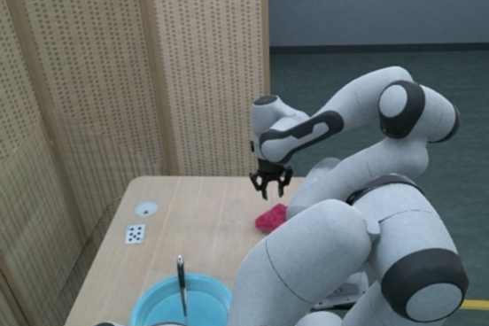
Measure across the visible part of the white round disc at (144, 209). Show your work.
Physical span ≈ 7.7 cm
Edges: (135, 209), (157, 209)
Span in pixels = 157 - 135 = 22 px
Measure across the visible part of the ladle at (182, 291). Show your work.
Physical span ≈ 16.2 cm
Edges: (180, 255), (184, 314)
Span in pixels = sqrt((184 - 180)^2 + (314 - 255)^2) = 59 px
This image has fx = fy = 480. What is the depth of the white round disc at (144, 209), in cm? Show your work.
Distance from the camera = focal length * physical span / span in pixels = 480 * 7.7 / 22 = 168.0 cm
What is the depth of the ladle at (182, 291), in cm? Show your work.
Distance from the camera = focal length * physical span / span in pixels = 480 * 16.2 / 59 = 131.8 cm
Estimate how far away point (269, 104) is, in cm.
130.1
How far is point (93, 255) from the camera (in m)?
2.19
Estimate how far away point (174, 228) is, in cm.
163.1
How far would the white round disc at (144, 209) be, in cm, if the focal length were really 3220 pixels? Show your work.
Distance from the camera = focal length * physical span / span in pixels = 3220 * 7.7 / 22 = 1127.0 cm
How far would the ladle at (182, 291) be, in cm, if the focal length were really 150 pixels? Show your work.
Distance from the camera = focal length * physical span / span in pixels = 150 * 16.2 / 59 = 41.2 cm
